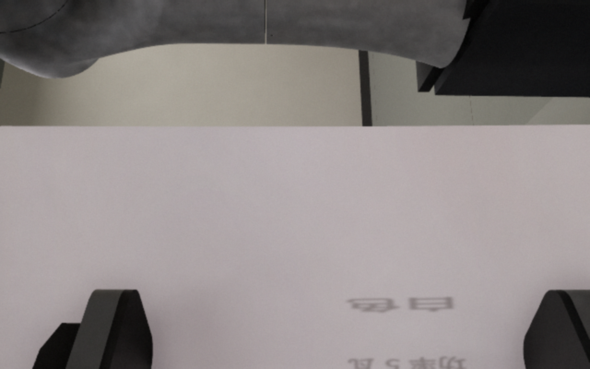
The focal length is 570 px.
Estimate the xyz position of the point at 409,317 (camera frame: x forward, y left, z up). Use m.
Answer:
(0.116, -0.023, -0.027)

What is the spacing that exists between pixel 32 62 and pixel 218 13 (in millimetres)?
174

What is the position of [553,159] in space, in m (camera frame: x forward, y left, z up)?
(0.128, -0.058, 0.006)

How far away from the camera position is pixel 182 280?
0.12 m

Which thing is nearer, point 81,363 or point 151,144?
point 81,363

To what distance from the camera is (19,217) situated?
0.12 metres

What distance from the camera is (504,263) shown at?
120 mm

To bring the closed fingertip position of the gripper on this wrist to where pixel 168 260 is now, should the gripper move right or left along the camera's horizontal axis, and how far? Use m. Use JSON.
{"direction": "left", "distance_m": 0.035}

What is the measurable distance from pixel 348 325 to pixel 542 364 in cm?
3.6

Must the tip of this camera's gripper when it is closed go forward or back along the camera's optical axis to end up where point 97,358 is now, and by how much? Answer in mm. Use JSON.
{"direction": "back", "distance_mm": 19}

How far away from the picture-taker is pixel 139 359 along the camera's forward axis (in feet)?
0.33

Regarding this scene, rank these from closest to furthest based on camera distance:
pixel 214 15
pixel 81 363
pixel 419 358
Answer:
pixel 81 363 < pixel 419 358 < pixel 214 15

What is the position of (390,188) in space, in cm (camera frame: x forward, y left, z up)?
(12.5, -2.1, -0.1)

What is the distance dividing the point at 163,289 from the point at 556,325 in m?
0.07

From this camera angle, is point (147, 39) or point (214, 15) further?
point (147, 39)

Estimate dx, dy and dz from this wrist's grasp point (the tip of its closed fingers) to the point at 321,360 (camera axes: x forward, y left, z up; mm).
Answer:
(7, 3, -11)

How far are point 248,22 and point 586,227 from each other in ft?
1.05

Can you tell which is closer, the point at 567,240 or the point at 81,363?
the point at 81,363

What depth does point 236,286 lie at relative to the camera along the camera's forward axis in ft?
0.38

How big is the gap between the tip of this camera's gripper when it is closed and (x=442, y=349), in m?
0.03

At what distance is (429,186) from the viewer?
12.5 cm

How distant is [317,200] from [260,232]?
0.047ft

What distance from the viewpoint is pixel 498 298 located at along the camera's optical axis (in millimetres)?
118

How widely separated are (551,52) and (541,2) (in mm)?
71

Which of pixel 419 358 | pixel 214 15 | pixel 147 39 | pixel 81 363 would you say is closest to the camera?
pixel 81 363

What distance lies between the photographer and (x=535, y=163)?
0.13 m

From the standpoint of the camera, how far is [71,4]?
42.4 cm
